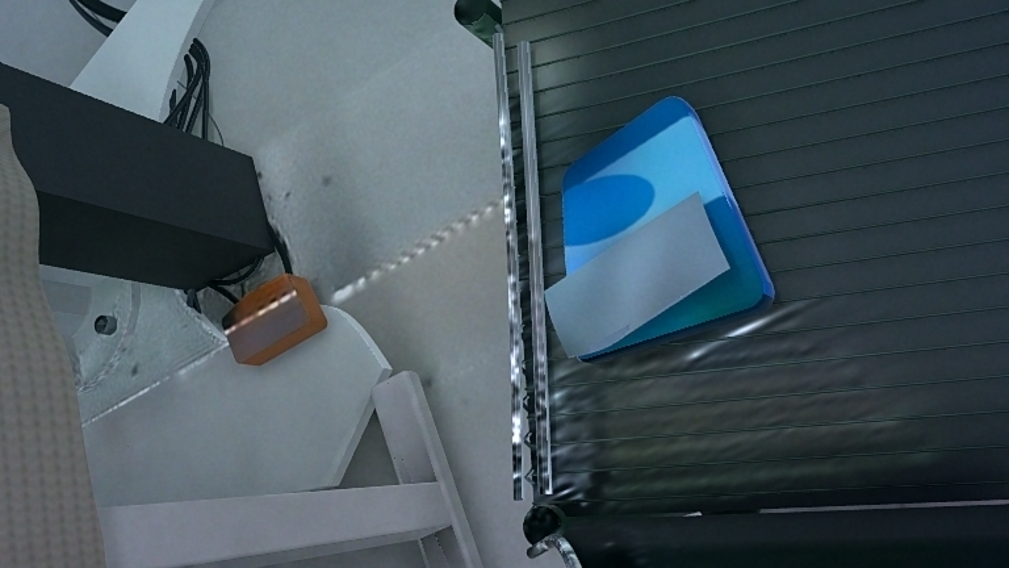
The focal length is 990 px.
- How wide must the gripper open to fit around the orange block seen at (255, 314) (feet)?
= 0.3
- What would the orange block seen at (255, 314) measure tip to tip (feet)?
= 0.4
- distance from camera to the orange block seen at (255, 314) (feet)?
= 4.0
